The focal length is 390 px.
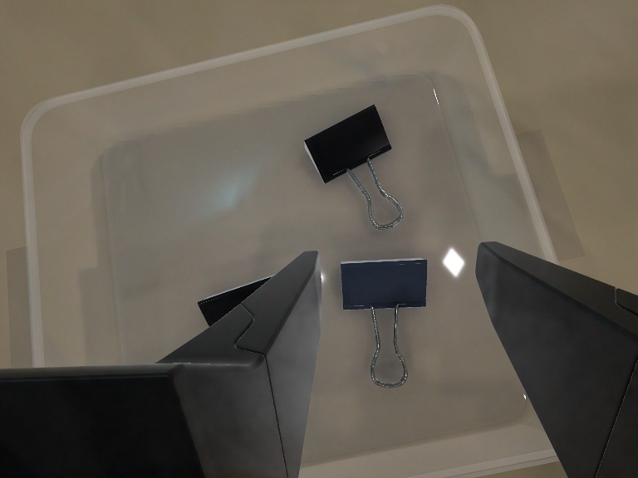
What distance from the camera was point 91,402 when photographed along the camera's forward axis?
0.113ft

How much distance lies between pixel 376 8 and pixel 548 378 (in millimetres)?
175

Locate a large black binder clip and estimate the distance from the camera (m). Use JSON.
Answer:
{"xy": [360, 146], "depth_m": 0.162}

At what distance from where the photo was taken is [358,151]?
0.533 ft

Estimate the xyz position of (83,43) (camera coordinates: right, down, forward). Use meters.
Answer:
(-0.117, -0.097, 0.195)

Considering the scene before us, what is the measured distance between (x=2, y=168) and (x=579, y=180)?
258mm

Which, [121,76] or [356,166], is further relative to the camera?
[121,76]

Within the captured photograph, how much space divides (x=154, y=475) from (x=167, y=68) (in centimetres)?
19.1

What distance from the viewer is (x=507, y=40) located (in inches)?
6.94

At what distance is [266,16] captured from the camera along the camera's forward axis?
189mm

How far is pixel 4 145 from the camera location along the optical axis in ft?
0.614

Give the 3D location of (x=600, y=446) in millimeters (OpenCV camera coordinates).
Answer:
(45, 33, 63)

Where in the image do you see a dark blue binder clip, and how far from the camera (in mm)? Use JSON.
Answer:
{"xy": [378, 280], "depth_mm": 148}

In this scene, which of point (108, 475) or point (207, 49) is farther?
point (207, 49)

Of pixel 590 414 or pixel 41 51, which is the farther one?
pixel 41 51

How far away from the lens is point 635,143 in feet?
0.534

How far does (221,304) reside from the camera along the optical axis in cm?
14.9

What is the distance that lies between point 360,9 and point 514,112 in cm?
8.6

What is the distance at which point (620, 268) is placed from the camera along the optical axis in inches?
6.06
